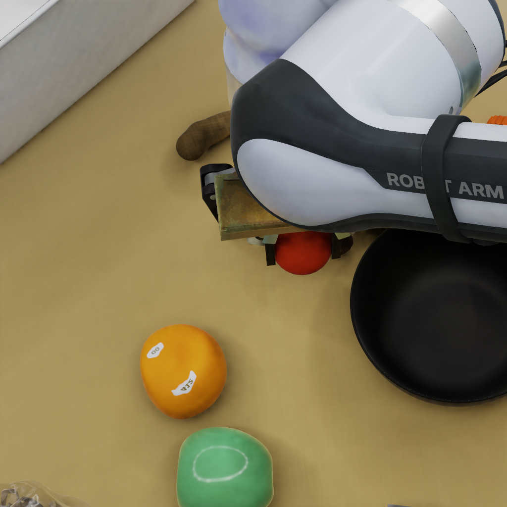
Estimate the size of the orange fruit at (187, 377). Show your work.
Actual size: about 7.5 cm
Edges: (162, 327), (204, 410)
Apparent size = sqrt((204 - 162)^2 + (410 - 327)^2) = 93 px
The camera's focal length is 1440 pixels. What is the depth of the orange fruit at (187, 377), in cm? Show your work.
Distance = focal length * actual size / apparent size = 1440 * 7.5 / 93 = 116.1 cm
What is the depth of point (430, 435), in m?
1.164
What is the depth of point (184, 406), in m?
1.146
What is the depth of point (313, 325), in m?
1.213
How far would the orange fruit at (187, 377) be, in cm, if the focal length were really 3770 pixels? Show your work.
Distance = focal length * actual size / apparent size = 3770 * 7.5 / 93 = 304.0 cm
